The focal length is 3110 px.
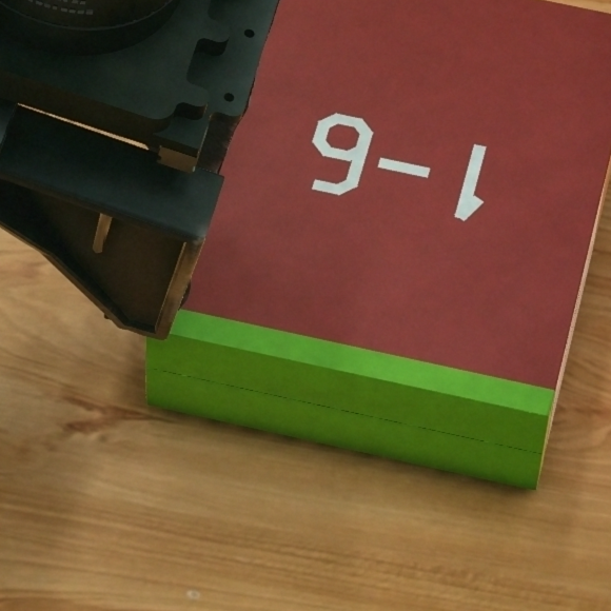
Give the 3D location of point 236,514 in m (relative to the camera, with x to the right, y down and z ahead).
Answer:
(-0.018, 0.055, 0.825)

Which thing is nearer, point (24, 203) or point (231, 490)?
point (24, 203)

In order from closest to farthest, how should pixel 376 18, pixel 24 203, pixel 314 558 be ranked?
pixel 24 203 < pixel 314 558 < pixel 376 18

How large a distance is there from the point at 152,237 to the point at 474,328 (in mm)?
105

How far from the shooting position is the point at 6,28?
0.704m

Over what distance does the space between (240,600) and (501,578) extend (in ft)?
0.226

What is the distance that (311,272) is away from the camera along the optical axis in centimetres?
82.7

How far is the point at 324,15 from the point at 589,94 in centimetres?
7.8

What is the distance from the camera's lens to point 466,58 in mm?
872

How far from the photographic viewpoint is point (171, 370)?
0.827 meters

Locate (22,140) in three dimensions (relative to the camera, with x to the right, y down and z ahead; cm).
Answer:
(-6.6, -3.8, 72.2)

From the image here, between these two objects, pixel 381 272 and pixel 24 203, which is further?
pixel 381 272

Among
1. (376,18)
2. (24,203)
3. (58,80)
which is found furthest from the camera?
(376,18)

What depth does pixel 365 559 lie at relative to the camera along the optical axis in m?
0.818

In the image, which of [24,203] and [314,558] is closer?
[24,203]

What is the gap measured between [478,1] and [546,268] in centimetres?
9.5

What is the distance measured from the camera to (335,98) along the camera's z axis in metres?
0.862

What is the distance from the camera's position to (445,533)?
0.823 metres

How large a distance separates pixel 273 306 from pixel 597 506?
10.2 cm

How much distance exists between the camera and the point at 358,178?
2.774 ft

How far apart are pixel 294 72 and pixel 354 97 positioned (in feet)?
0.062

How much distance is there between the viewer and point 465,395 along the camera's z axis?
805 mm

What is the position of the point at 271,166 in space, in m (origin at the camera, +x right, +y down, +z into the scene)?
(-0.009, -0.038, 0.847)
